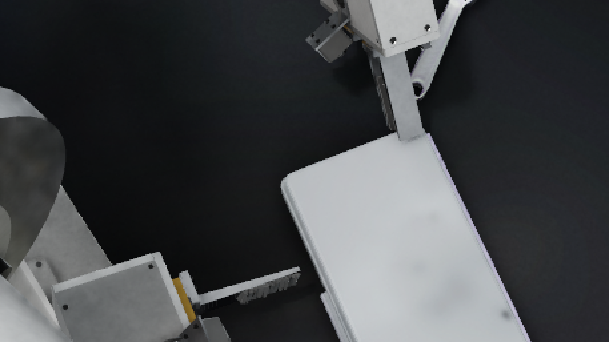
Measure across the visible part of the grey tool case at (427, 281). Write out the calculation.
Physical span: about 13.2 cm
Opposite edges: (334, 327), (487, 253)
Span in the image = sqrt((487 - 334)^2 + (327 - 253)^2) = 170 px
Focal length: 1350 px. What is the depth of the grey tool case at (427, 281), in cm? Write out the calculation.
Depth = focal length * physical span / span in the image = 1350 * 13.2 / 170 = 104.8 cm
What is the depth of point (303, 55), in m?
1.135
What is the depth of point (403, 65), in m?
1.037
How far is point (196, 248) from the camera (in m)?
1.083
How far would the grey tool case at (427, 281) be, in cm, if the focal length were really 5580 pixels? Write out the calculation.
Depth = focal length * physical span / span in the image = 5580 * 13.2 / 170 = 433.3 cm
